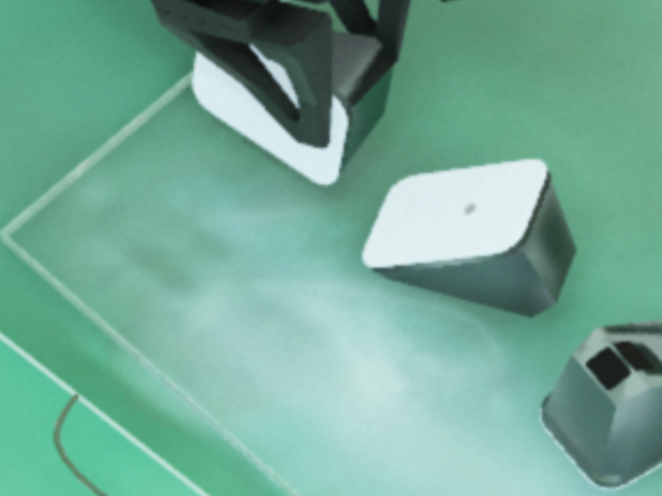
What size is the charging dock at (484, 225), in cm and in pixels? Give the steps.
Actual size: about 7.3 cm
Endpoints: (385, 198), (576, 250)
Size in pixels = sqrt((576 - 385)^2 + (250 - 198)^2) = 198 px
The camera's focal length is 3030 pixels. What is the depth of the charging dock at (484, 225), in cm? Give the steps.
Depth = focal length * actual size / size in pixels = 3030 * 7.3 / 198 = 111.7 cm
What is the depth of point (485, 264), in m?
1.074
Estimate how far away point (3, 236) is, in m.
1.120
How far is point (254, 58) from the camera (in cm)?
109.1
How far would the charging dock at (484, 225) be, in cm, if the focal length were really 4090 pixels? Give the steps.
Depth = focal length * actual size / size in pixels = 4090 * 7.3 / 198 = 150.8 cm
